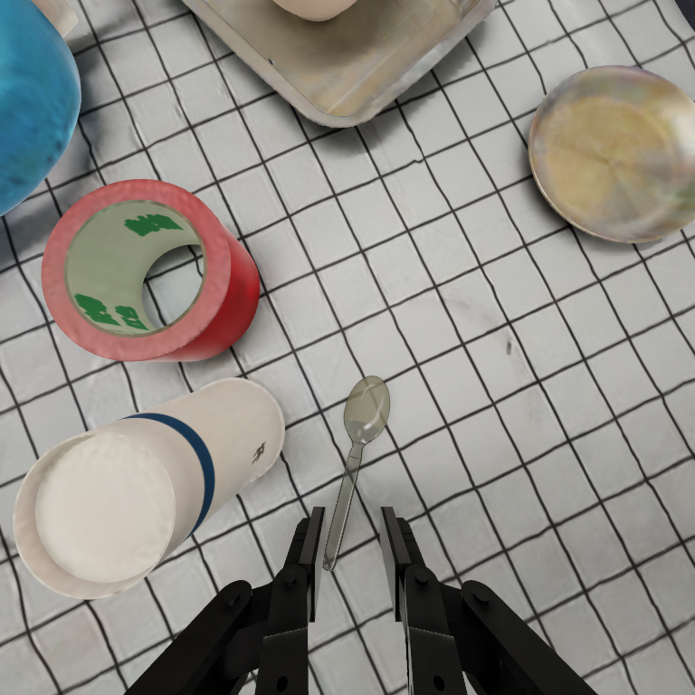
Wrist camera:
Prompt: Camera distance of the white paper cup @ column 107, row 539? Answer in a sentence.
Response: The camera sees the white paper cup @ column 107, row 539 at a depth of 2.9 in.

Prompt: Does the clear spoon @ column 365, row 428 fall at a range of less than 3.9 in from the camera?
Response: no

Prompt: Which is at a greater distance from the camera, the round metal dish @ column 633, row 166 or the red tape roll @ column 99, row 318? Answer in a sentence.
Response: For the round metal dish @ column 633, row 166 versus the red tape roll @ column 99, row 318, the deeper object is the round metal dish.

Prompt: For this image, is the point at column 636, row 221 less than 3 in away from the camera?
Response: no

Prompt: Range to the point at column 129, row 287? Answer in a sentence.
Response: The distance between the camera and the point at column 129, row 287 comes out to 5.9 in.

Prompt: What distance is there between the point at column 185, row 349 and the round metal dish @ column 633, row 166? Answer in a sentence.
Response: Measured in 3D, the distance from the point at column 185, row 349 to the round metal dish @ column 633, row 166 is 13.3 in.

